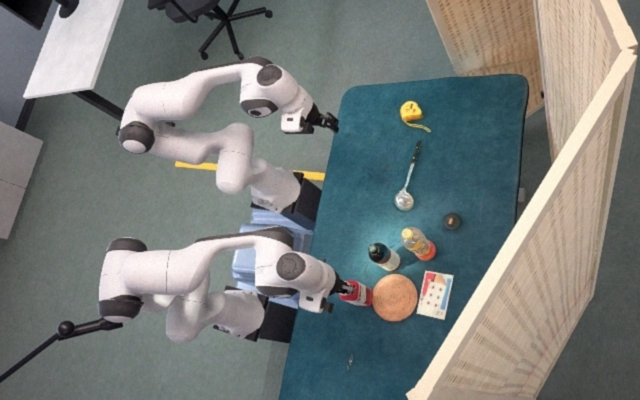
The estimated distance from the silver ladle @ (401, 202) to the round woven coaster @ (398, 287) is 0.29 m.
The estimated distance from the fruit drink bottle @ (424, 251) to the yellow tape measure @ (411, 109) is 0.56 m.
The estimated distance from pixel (269, 294) to pixel (379, 306) is 0.53 m.
The estimated distance from pixel (560, 171) to pixel (460, 328) is 0.21 m.
The estimated distance from pixel (273, 182) to pixel (419, 146) is 0.55 m.
The distance from the camera to the silver ladle @ (401, 202) is 1.66 m.
The image puts the fruit drink bottle @ (424, 251) at a depth of 1.51 m.
Of pixel (560, 171) and the yellow tape measure @ (411, 109), the more distant from the viewpoint is the yellow tape measure @ (411, 109).
